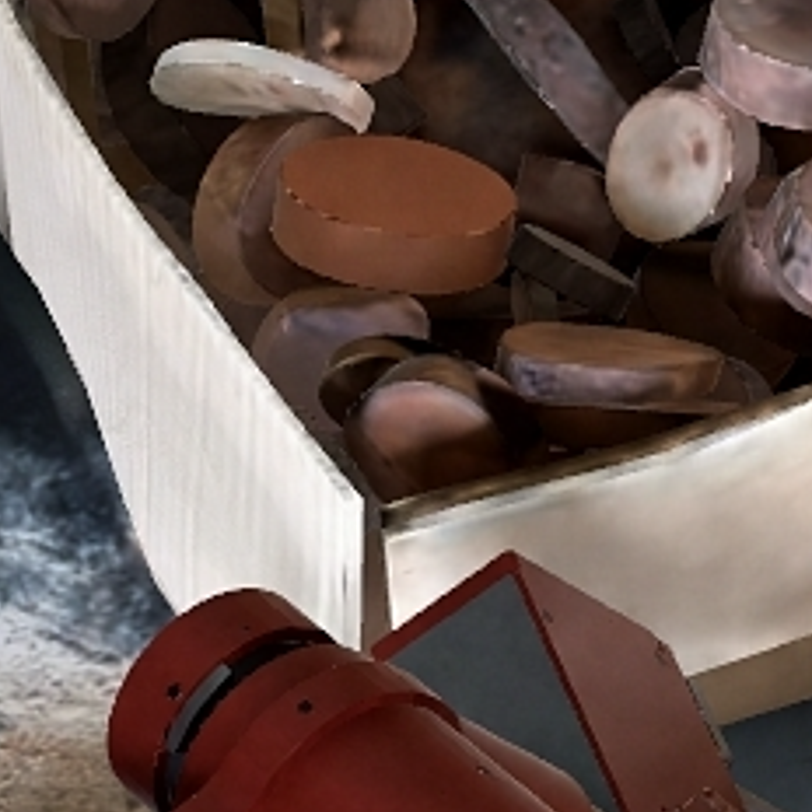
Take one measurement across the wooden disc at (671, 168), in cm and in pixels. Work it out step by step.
Actual size: about 4.5 cm
Edges: (619, 221), (734, 106)
Size in the image = sqrt((734 - 619)^2 + (221 - 106)^2) = 163 px
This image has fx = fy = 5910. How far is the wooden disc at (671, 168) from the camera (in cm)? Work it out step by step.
Depth = focal length * actual size / size in the image = 5910 * 4.5 / 163 = 163.2 cm
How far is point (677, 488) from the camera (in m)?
1.45
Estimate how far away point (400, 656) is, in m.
1.37
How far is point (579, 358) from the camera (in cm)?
147.6
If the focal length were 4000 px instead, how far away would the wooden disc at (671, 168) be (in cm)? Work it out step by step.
Depth = focal length * actual size / size in the image = 4000 * 4.5 / 163 = 110.4 cm
